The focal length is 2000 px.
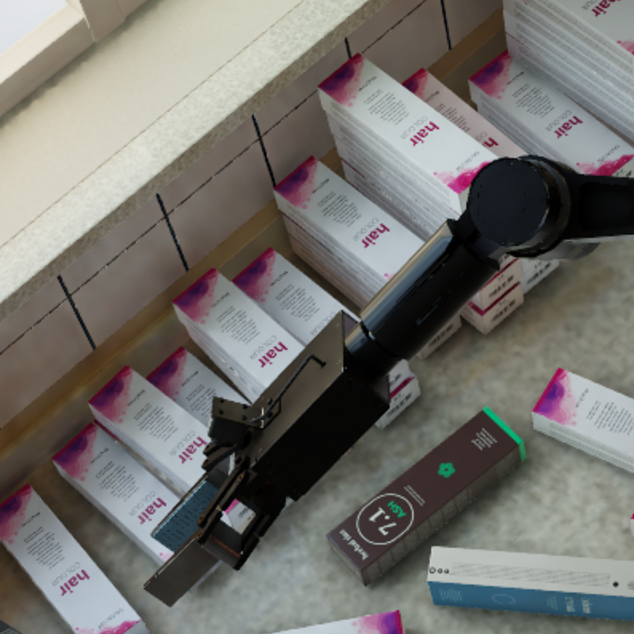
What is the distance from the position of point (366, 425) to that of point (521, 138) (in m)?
0.52

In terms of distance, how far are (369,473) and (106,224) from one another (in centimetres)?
30.0

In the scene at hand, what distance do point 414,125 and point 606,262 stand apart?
226mm

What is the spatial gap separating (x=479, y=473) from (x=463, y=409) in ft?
0.27

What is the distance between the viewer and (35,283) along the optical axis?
1487 mm

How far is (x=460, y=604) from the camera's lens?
1.53 m

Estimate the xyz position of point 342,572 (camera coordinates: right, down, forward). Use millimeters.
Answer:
(20, 201, 1569)

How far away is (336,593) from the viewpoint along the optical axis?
1.56 meters

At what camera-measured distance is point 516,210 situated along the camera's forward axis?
1253 millimetres

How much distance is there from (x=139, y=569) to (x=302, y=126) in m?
0.39

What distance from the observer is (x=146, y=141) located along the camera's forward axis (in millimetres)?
1531

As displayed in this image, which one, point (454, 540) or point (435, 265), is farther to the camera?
point (454, 540)

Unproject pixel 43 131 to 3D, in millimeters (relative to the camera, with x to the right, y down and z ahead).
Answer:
(-211, -143, 1553)

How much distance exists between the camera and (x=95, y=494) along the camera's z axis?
5.281 feet

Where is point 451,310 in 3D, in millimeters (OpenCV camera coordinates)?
(85, -4, 1275)

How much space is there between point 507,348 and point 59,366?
1.205 ft

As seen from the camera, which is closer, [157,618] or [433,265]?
[433,265]

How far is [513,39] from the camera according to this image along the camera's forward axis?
171.6 centimetres

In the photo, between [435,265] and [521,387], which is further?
[521,387]

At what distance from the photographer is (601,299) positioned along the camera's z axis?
166.4 cm

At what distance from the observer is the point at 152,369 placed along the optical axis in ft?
5.58
